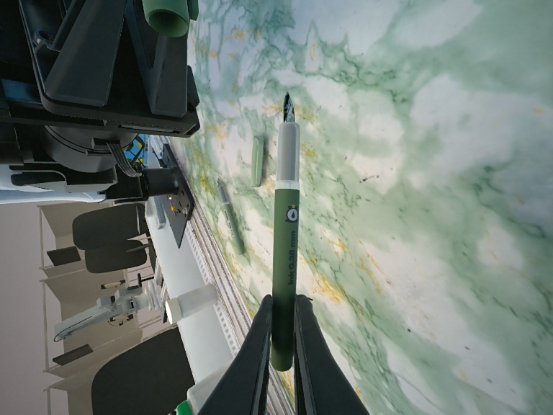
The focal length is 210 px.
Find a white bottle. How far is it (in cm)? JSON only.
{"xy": [189, 302], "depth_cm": 38.3}
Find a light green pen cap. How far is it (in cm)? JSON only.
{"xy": [254, 171], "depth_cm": 24.2}
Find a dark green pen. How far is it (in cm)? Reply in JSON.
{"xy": [282, 274], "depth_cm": 9.0}
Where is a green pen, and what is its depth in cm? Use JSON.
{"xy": [237, 241], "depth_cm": 30.8}
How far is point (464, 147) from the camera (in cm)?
11.3
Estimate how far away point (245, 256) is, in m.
0.313
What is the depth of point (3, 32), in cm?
8.7
